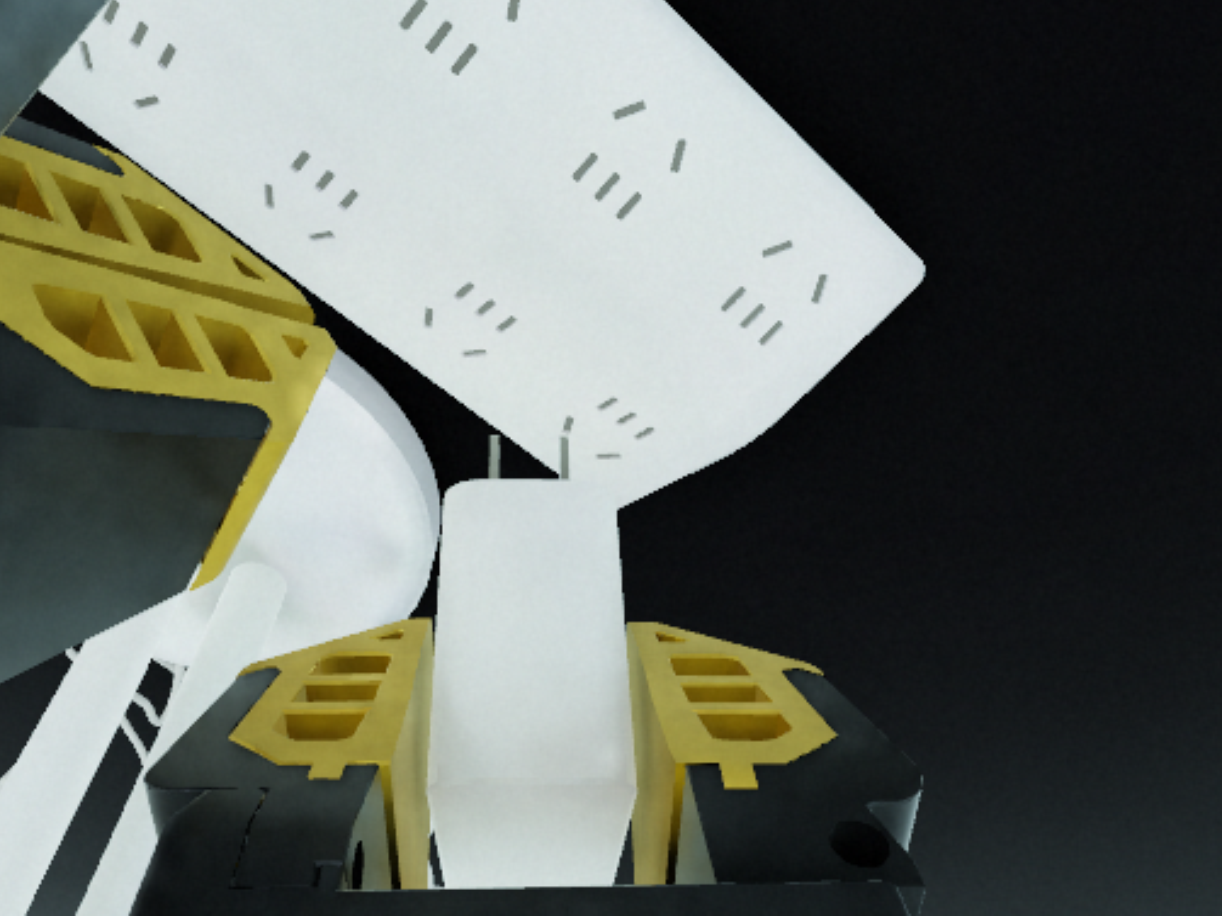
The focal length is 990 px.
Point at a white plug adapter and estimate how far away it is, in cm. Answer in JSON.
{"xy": [501, 611], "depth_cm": 14.9}
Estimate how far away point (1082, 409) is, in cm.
27.1
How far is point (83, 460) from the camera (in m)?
0.102
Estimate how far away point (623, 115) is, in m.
0.203
